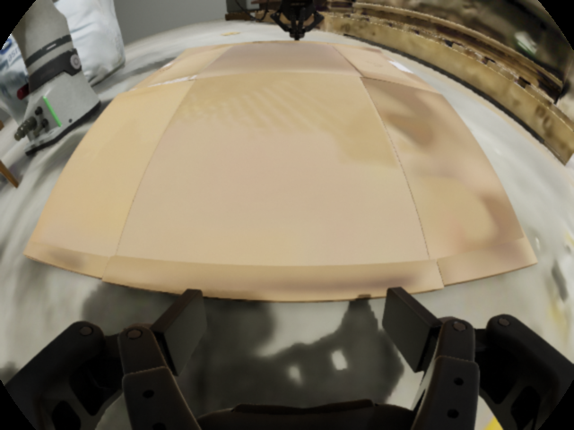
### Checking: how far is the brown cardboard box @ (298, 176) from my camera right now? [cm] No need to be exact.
roughly 16 centimeters

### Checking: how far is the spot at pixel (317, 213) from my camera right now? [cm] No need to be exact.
roughly 14 centimeters

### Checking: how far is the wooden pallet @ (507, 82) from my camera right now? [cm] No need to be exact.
roughly 32 centimeters

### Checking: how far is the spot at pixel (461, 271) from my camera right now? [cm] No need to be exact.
roughly 12 centimeters

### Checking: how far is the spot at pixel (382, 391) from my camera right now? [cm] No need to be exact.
roughly 8 centimeters

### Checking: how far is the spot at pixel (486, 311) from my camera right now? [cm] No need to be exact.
roughly 10 centimeters

